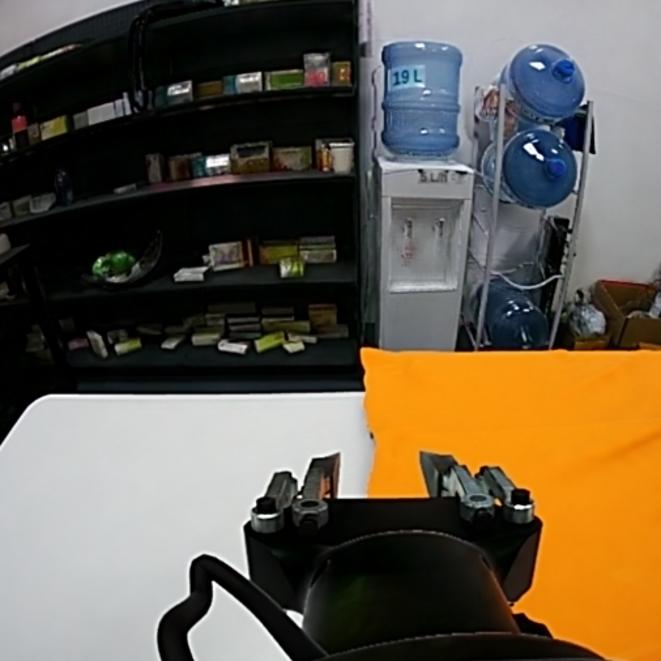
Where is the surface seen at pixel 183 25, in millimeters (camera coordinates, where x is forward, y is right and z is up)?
(1057, -506, 1019)

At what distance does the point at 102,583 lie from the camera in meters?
0.232

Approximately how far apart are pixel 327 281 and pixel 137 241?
1.018m

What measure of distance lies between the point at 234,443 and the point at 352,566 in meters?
0.300

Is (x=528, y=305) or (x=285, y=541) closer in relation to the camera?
(x=285, y=541)

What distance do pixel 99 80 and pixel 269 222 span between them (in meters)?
1.070

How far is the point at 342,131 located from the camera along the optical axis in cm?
154.3

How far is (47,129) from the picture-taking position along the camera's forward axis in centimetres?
128.8

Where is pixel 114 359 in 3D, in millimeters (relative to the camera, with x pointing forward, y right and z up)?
(1780, -1034, -124)

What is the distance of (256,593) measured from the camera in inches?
2.80

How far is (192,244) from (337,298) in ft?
2.387

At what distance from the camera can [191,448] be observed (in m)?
0.352

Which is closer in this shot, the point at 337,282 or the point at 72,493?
the point at 72,493

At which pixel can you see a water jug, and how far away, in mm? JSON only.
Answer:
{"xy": [525, 160], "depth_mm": 1162}

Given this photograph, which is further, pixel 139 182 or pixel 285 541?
pixel 139 182

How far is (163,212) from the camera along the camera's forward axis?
174.6 centimetres

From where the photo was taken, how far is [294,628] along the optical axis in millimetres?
57

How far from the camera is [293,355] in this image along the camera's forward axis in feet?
5.658
